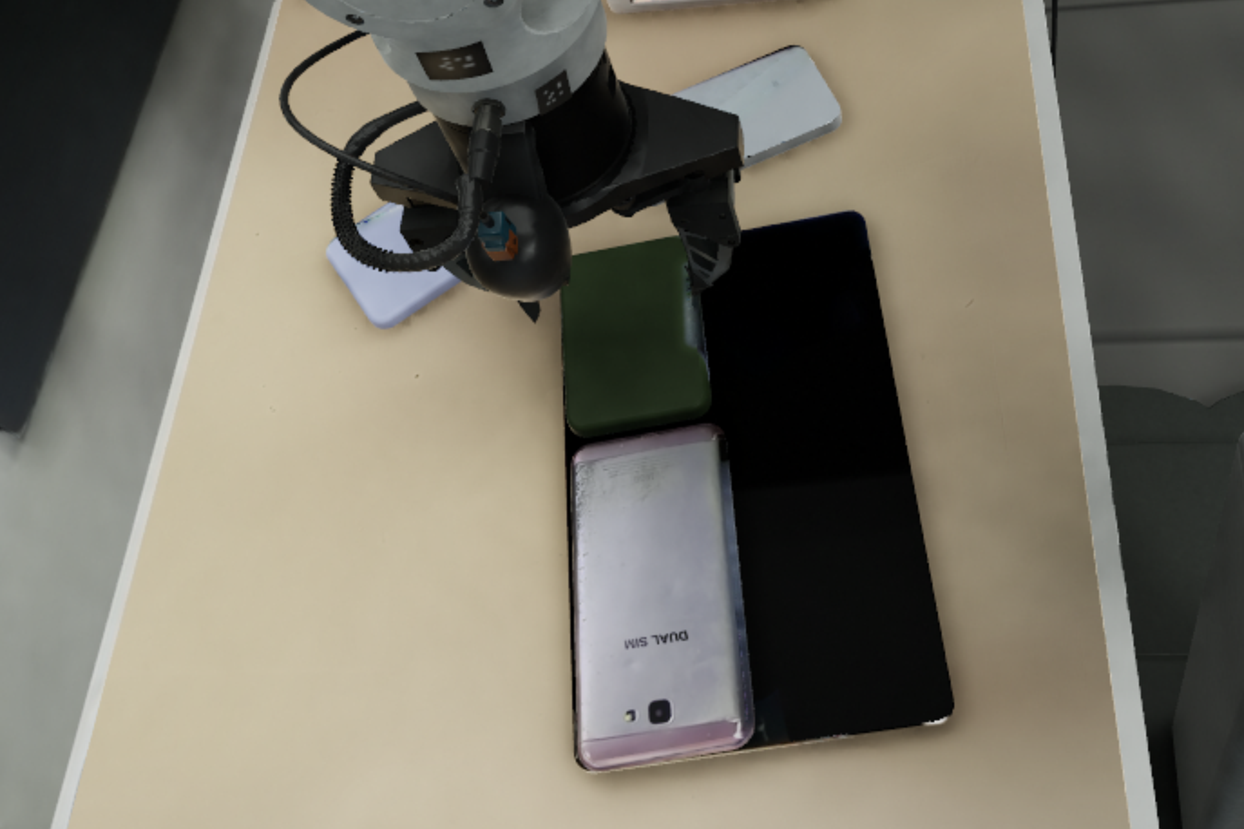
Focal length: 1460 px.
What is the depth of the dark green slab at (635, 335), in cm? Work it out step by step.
Actual size ≈ 6.6 cm
Edge pixels: (563, 344), (704, 328)
Size in pixels = √((704 − 563)² + (344 − 328)²) = 142 px
Depth = focal length × actual size / size in pixels = 1460 × 6.6 / 142 = 67.9 cm
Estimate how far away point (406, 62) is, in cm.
47.9
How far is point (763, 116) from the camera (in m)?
0.74
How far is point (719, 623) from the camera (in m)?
0.59
